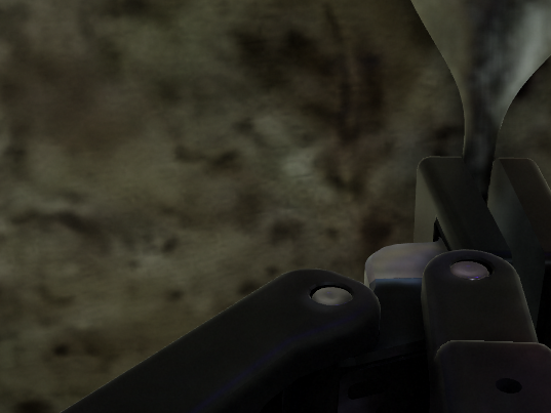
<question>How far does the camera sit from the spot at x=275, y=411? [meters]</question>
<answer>I'd estimate 0.131 meters.</answer>
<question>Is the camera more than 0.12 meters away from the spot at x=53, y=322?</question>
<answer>yes</answer>
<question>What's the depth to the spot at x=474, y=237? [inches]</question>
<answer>It's about 5.5 inches away.</answer>
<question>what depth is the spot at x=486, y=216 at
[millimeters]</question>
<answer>About 145 millimeters.</answer>
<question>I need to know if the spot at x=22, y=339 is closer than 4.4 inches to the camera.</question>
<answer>no</answer>
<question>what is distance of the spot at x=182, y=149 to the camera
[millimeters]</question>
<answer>It's roughly 179 millimeters from the lens.</answer>
